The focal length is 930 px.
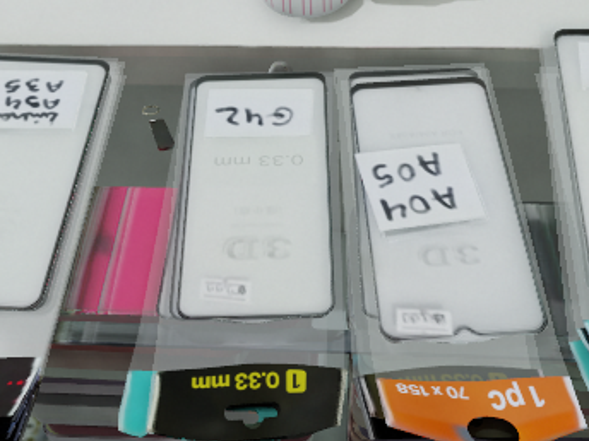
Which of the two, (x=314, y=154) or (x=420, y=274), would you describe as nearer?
(x=420, y=274)

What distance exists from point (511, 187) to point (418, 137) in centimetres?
5.4

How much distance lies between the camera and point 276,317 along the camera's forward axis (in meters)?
0.409

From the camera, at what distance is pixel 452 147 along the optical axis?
18.42 inches

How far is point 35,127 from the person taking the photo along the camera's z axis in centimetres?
46.3

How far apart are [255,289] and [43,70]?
6.82 inches

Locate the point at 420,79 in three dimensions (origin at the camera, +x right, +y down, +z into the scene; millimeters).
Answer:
(67, -76, 501)

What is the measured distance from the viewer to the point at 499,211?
0.442 m

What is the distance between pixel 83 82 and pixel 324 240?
0.155 metres

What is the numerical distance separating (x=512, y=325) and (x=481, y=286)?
0.077 feet

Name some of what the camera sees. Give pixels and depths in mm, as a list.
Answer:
- pack [442,129]: 477 mm

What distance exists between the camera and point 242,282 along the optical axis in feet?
1.381

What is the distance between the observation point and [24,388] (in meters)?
0.365

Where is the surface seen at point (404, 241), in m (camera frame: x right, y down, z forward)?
(0.051, 0.010, 0.432)

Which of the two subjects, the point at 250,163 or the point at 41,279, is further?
the point at 250,163

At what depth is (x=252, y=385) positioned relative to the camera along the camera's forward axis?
15.26 inches

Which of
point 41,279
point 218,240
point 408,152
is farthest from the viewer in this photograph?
point 408,152

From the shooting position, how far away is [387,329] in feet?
1.322
